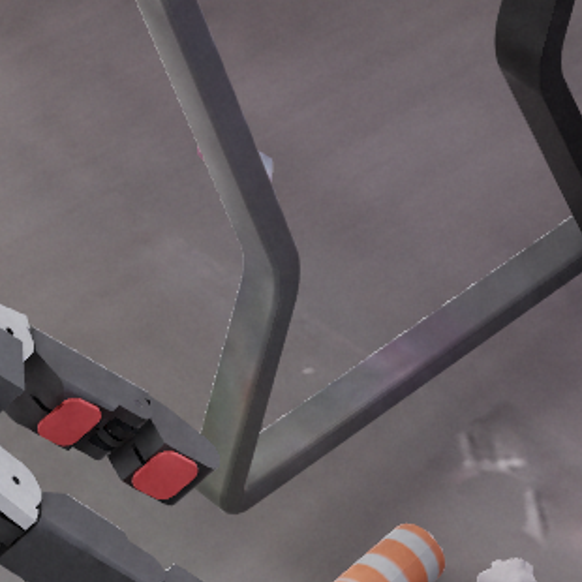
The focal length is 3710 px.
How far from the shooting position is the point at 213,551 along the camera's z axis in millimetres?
2843

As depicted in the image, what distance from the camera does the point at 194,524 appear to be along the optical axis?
286.4cm

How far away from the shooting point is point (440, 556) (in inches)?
110.02

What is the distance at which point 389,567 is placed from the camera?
2767 mm

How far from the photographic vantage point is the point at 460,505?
2898 mm

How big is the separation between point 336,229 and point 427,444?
0.912 ft

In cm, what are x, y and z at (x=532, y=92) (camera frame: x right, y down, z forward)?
(18.4, -15.1, 284.0)

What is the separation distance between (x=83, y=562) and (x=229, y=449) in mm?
774

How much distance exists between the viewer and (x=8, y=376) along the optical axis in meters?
1.985

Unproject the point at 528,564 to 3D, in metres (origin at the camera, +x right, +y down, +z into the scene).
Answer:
(0.181, 0.209, 2.827)

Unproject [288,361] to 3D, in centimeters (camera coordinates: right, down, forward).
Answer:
(-0.2, 5.7, 302.1)

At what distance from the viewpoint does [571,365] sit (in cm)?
303.8

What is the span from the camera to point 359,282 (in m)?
3.105

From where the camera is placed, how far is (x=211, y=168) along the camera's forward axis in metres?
2.606
